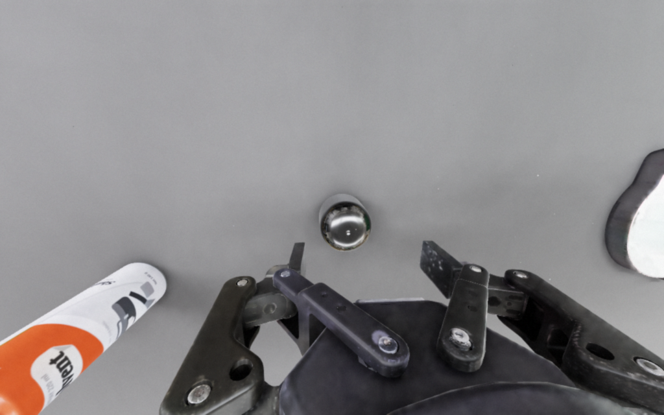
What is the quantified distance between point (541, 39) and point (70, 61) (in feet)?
1.477

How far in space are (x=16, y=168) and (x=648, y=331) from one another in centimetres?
83.6

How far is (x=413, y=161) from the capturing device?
0.243 meters

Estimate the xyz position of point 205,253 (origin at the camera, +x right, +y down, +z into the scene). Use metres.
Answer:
(-0.146, 0.053, 0.253)

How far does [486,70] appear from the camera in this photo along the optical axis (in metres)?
0.225

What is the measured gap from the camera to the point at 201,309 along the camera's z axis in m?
0.271

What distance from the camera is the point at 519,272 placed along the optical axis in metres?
0.111

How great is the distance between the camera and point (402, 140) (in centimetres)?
23.7

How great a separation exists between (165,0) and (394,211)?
0.294 meters

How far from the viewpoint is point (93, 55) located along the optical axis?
19.8 cm

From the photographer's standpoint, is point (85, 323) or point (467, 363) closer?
point (467, 363)

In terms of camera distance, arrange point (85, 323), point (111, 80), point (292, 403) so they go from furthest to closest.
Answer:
point (111, 80) > point (85, 323) > point (292, 403)

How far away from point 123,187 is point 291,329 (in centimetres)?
24.7

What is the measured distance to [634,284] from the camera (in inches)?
12.20

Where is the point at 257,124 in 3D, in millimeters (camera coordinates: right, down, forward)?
(-76, -84, 222)

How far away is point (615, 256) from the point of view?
0.287m

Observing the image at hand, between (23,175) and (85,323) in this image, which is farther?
(23,175)
